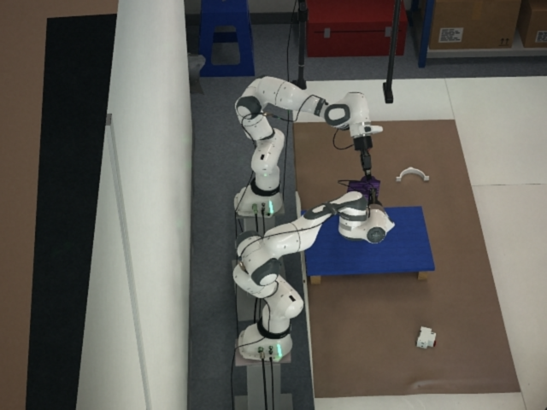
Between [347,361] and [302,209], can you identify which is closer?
[347,361]

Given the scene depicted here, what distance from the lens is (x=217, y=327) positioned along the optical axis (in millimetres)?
5231

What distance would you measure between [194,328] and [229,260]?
1.555 ft

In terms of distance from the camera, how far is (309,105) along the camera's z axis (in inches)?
172.01

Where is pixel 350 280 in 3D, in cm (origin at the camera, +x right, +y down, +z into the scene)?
(32.9, 32.2, 447.0)

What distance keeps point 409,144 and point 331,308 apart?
109.1 centimetres

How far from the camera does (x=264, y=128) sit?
4573mm

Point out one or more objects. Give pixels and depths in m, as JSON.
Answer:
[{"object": "white circuit breaker", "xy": [426, 336], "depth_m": 4.221}]

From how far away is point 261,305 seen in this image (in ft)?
17.416

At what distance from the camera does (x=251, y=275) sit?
3788 millimetres

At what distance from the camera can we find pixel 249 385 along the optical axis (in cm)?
442.0

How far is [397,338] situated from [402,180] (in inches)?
36.18

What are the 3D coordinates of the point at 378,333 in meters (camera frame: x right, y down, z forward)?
(0.426, 0.524, 4.276)

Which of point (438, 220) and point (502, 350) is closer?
point (502, 350)

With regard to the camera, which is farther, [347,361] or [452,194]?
[452,194]

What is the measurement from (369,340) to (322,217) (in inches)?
27.10

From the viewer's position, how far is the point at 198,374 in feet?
16.517

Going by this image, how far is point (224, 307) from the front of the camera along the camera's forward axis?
17.448 ft
